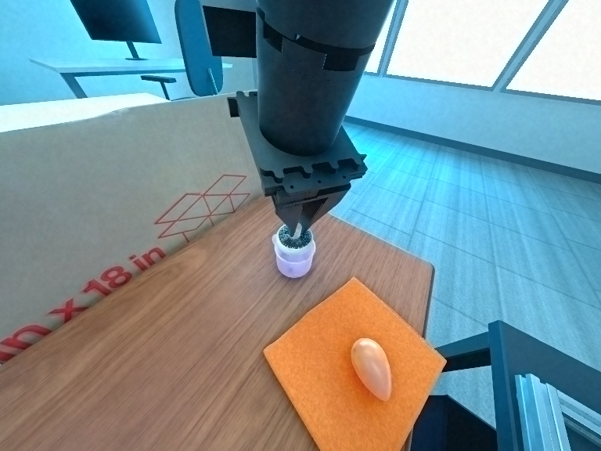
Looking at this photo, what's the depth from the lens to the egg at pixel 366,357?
approx. 152 mm
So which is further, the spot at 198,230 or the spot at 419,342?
the spot at 198,230
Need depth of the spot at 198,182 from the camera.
approx. 246 mm
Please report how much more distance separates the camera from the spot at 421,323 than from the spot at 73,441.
approx. 74 mm
